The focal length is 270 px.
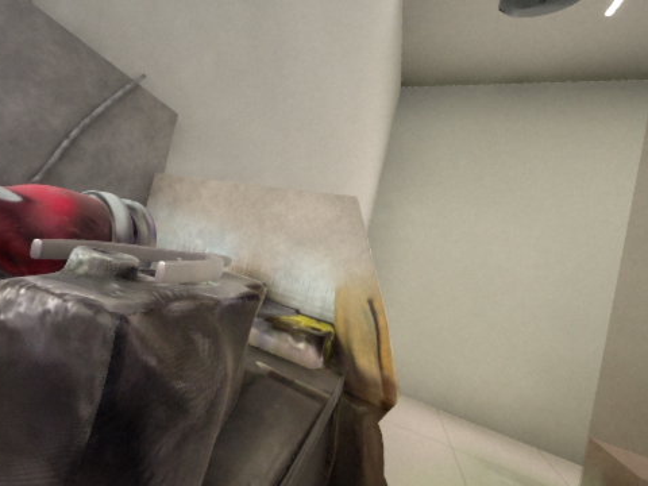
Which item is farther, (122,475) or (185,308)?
(185,308)

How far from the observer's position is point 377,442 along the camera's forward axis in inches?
7.50

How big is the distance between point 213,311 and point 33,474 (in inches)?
1.91

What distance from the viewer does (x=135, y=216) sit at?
0.14 metres

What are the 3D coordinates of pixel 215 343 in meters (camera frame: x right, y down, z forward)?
(-0.035, 0.031, 0.077)

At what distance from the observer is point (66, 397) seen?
4.4 centimetres

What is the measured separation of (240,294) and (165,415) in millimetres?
47

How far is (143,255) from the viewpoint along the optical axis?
10.2cm

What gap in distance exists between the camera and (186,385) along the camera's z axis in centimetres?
6.3

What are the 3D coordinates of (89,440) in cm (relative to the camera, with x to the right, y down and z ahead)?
(-4.5, 3.7, 4.3)

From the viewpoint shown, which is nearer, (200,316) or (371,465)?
(200,316)

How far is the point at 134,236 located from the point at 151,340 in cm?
10.1

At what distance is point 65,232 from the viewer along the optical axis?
9.7 centimetres

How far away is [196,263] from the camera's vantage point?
74mm

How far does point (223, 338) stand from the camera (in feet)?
0.28

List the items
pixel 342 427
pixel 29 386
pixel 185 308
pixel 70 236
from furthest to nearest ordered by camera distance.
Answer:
pixel 342 427
pixel 70 236
pixel 185 308
pixel 29 386

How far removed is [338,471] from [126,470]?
0.556 ft
